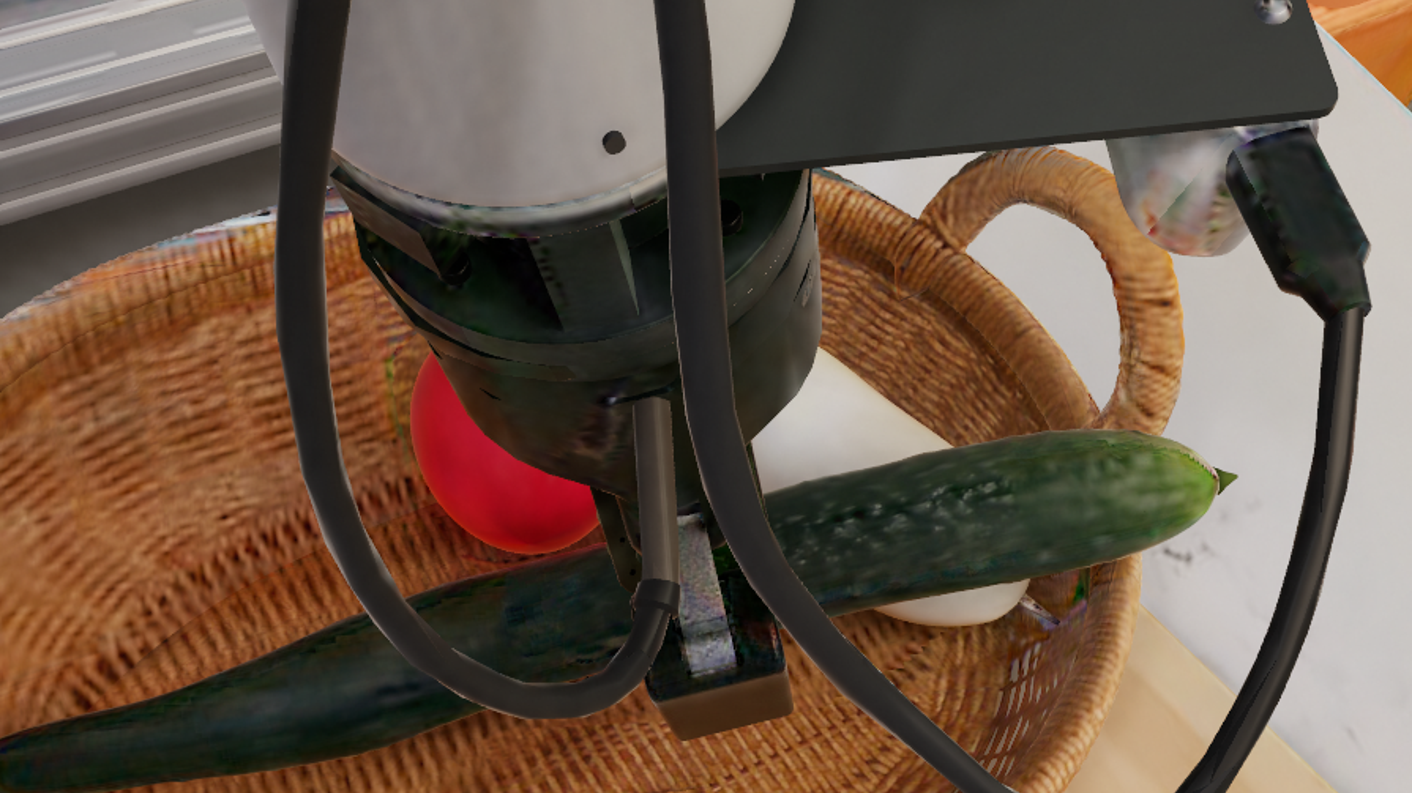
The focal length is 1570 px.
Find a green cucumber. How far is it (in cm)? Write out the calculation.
Position in the image: (994, 503)
Edge pixels: (992, 441), (1019, 581)
Size in pixels = √((1019 − 992)² + (581 − 441)²) = 143 px
Real size ≈ 4.0 cm
Distance = focal length × real size / size in pixels = 1570 × 4.0 / 143 = 43.9 cm
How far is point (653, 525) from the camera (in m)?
0.241
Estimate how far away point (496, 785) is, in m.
0.456
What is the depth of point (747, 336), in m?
0.263
